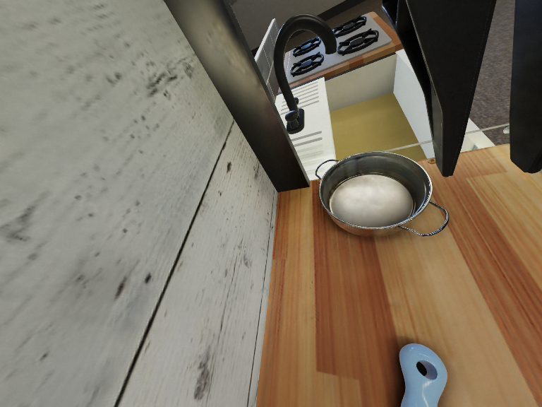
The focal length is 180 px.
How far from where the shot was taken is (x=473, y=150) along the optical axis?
0.612 feet

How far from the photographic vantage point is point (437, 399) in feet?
0.335

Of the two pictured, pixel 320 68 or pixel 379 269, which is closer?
pixel 379 269

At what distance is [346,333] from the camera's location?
144 mm

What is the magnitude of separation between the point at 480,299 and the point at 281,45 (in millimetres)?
343

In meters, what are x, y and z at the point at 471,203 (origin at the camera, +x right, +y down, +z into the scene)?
(0.179, 0.000, 0.160)

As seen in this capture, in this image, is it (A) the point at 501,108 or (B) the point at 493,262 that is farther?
(A) the point at 501,108

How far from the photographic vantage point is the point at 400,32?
9.4cm

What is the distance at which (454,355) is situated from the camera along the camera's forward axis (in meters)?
0.116

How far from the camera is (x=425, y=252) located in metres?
0.153

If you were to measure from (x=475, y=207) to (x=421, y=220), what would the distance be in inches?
1.62

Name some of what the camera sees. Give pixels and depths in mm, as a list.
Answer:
- silver metal vessel [402, 184]: 194 mm

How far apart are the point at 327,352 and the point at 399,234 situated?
120mm

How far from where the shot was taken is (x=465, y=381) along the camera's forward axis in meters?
0.109

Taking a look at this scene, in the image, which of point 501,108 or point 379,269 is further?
point 501,108

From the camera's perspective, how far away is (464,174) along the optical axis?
0.177 meters

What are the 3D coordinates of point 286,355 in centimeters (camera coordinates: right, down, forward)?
(1.3, 12.7, 15.1)

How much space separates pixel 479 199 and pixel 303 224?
0.521ft
